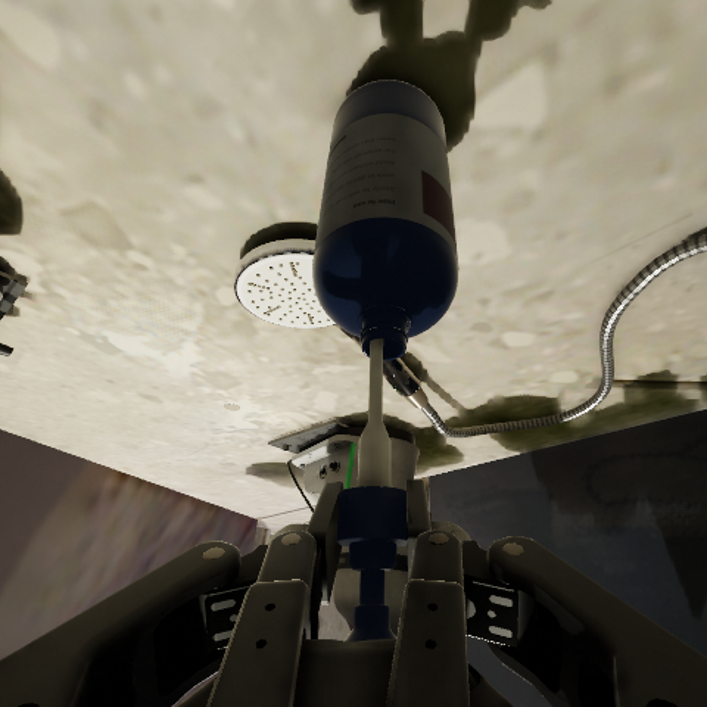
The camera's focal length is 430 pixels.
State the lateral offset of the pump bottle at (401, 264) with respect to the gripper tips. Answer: right 0.9 centimeters
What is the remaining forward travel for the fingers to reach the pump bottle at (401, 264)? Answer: 3.2 centimeters
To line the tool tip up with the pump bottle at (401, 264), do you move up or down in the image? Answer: up
